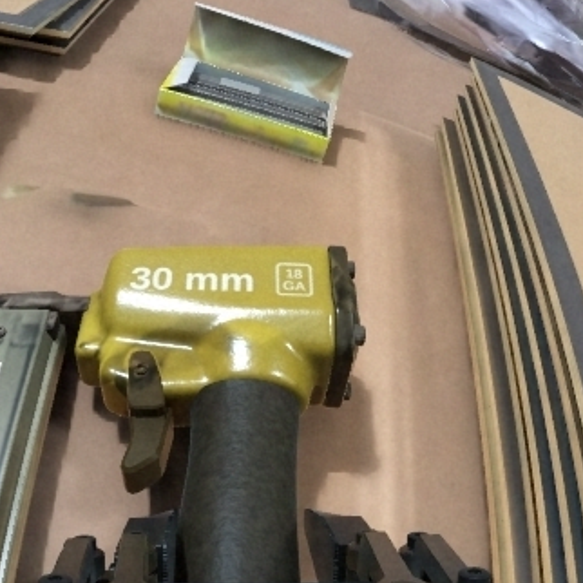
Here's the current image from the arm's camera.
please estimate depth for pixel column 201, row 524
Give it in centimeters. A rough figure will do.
Around 19 centimeters.
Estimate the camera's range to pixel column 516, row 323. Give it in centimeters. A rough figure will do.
That's 31 centimeters.
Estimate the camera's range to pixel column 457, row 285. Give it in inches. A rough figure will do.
The depth is 16 inches.
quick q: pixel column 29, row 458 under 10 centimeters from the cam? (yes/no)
no
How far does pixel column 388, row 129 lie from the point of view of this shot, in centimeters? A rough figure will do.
55 centimeters.
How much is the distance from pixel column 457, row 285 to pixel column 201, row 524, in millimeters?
Looks like 271 millimeters.
